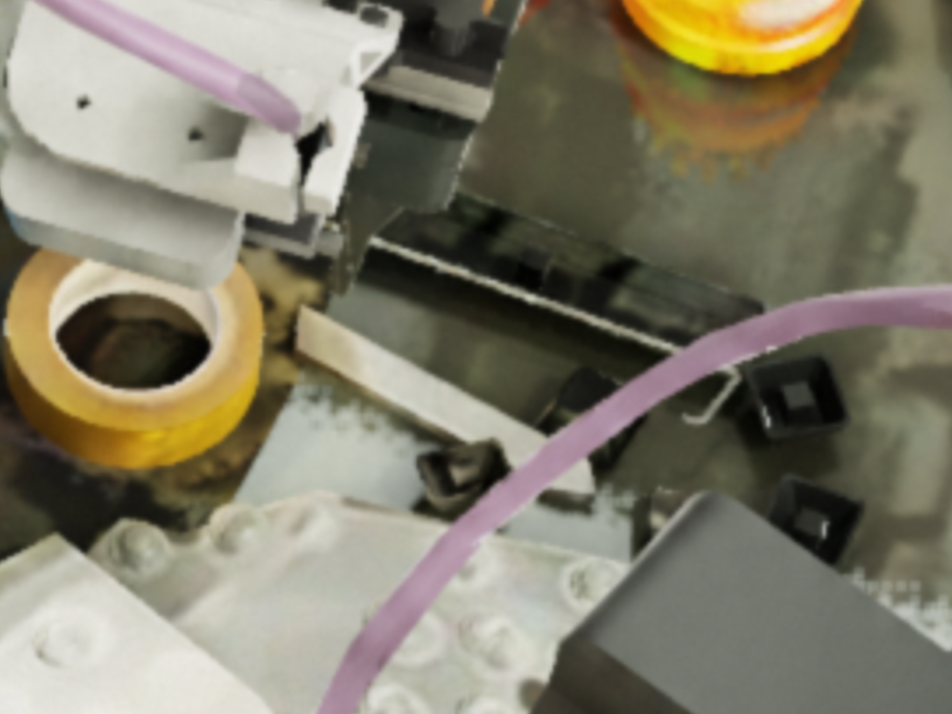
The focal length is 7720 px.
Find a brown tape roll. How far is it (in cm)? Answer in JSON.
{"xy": [229, 309], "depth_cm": 153.5}
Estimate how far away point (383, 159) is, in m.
1.38
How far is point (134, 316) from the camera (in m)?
1.55
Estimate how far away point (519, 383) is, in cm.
154.8
